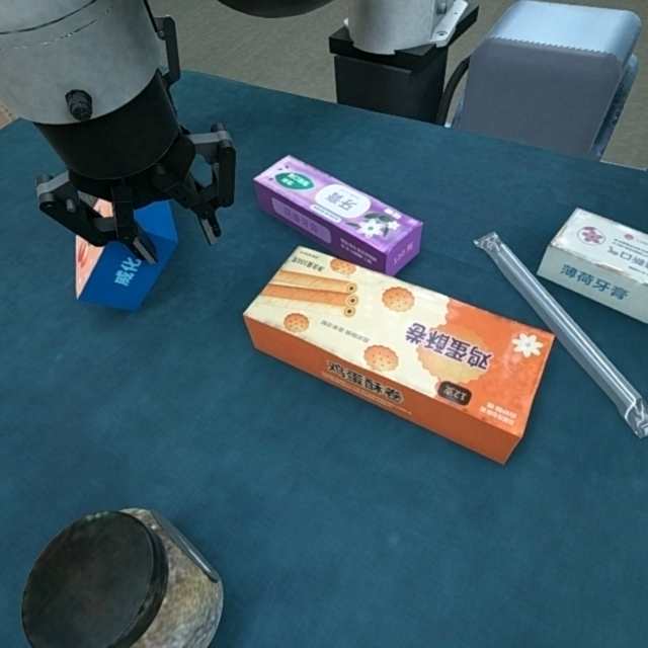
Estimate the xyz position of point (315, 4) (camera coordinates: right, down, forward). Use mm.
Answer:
(-3, -117, 165)

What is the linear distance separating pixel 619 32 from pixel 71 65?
75.6 centimetres

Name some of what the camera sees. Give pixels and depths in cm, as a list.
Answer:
- clear plastic tube (594, 358): 36.2 cm
- biscuit box (324, 326): 35.5 cm
- purple box (297, 205): 46.6 cm
- white toothpaste box (610, 266): 37.9 cm

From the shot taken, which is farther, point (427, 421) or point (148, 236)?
point (148, 236)

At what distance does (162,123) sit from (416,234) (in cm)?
25.5

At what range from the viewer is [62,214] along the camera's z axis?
1.011 ft

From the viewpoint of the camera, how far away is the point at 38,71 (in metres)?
0.198

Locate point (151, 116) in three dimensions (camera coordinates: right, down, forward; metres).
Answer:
(-0.097, -0.116, 0.253)

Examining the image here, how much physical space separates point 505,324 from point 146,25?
0.964 feet

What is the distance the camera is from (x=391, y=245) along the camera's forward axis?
0.417 m

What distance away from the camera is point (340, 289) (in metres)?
0.377

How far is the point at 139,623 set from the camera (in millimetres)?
208

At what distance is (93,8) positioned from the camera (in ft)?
0.625

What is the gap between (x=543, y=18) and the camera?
0.692 m

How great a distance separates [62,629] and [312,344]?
21.8cm

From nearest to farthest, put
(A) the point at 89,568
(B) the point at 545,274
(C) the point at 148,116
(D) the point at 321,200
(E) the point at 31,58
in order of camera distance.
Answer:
(E) the point at 31,58 → (A) the point at 89,568 → (C) the point at 148,116 → (B) the point at 545,274 → (D) the point at 321,200

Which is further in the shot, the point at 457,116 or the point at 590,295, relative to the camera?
the point at 457,116

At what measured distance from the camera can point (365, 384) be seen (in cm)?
34.9
